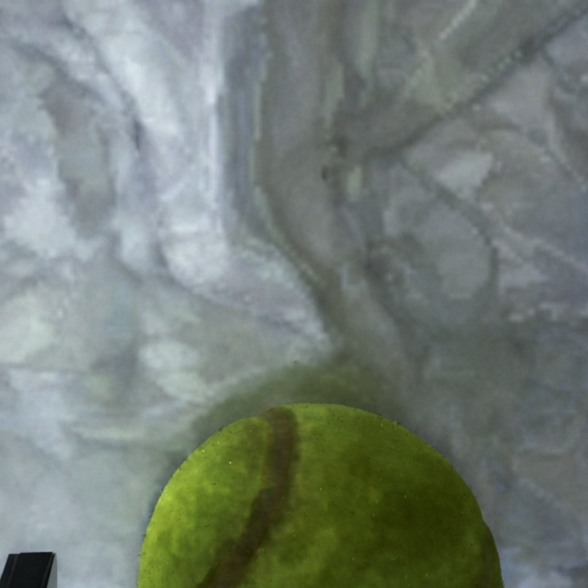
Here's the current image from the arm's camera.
> If the gripper moves 5 centimetres in the direction it points, is it still short of the surface at (159,456), or not?
no
> In the picture from the camera on the wrist, what's the up/down difference between the surface at (159,456) and the gripper's direction line (centimetres)?
1.0 centimetres up
> Where does the surface at (159,456) sit, left or right, with respect to the gripper?
left
